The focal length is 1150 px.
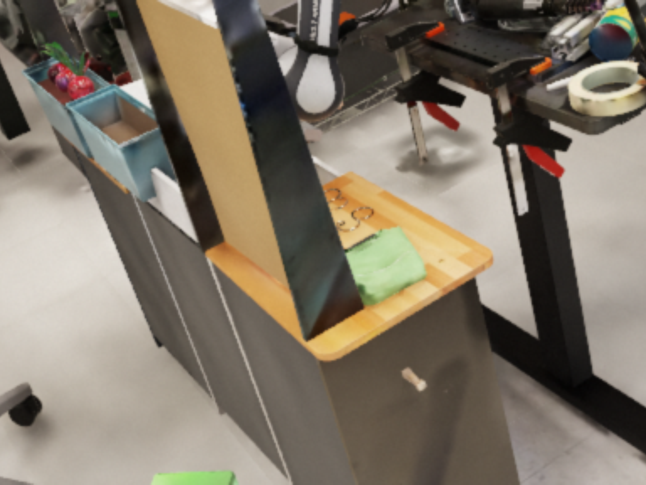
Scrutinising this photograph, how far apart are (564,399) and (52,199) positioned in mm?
1868

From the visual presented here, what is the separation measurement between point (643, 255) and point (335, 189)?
3.003 feet

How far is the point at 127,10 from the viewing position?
162.7cm

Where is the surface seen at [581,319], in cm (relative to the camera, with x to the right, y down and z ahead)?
(46.8, 13.9, 209.9)

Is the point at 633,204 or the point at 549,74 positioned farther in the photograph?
the point at 633,204

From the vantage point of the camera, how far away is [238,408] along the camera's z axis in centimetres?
222.7

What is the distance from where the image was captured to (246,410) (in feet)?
7.11

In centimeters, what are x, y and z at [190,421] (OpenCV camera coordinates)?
(-27.9, 37.9, 242.3)

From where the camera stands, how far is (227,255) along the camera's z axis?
5.972 ft

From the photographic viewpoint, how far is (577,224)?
2667 mm

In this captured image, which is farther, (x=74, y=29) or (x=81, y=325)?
(x=74, y=29)

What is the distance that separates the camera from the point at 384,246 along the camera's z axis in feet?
5.61

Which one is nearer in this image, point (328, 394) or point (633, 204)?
point (328, 394)

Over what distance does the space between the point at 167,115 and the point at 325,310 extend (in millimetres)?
399

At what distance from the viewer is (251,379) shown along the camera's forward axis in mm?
2012

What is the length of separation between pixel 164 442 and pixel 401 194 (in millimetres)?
962

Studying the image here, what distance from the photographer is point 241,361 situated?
2.01 m
